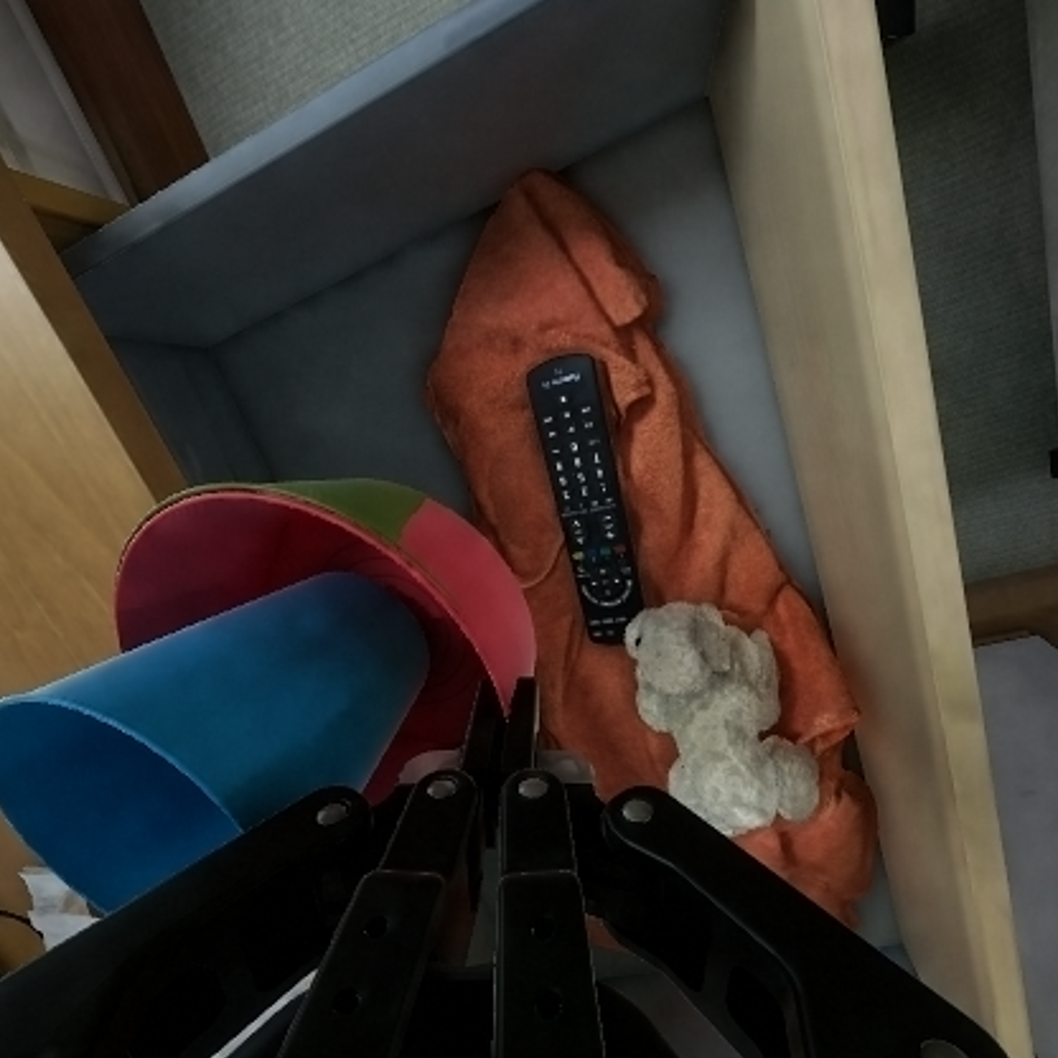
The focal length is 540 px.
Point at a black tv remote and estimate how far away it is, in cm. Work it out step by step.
Position in the image: (565, 405)
Opposite edges: (557, 507), (623, 493)
Apparent span = √((623 - 557)² + (507 - 493)²) = 67 px
Real span ≈ 4.9 cm
Distance = focal length × real span / apparent span = 540 × 4.9 / 67 = 39.5 cm
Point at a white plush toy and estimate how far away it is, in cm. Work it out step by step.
Position in the image: (690, 659)
Opposite edges: (678, 600), (761, 826)
Apparent span = √((761 - 678)² + (826 - 600)²) = 241 px
Real span ≈ 15.8 cm
Distance = focal length × real span / apparent span = 540 × 15.8 / 241 = 35.4 cm
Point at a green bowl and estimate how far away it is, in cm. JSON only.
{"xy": [380, 509], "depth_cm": 13.1}
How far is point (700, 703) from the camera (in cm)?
37.5
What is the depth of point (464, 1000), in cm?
6.8
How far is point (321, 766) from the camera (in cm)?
12.2
